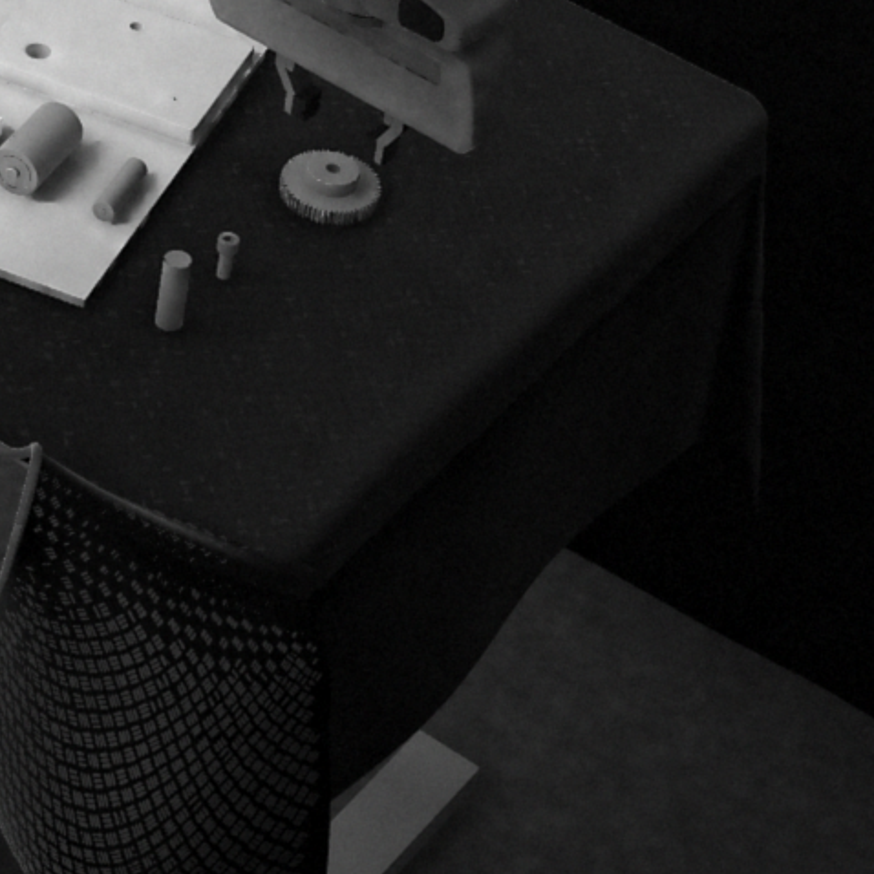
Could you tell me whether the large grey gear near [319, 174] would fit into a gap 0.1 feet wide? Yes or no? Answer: No.
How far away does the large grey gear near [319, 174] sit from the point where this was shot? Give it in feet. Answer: 6 feet.
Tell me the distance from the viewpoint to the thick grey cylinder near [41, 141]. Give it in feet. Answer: 6 feet.
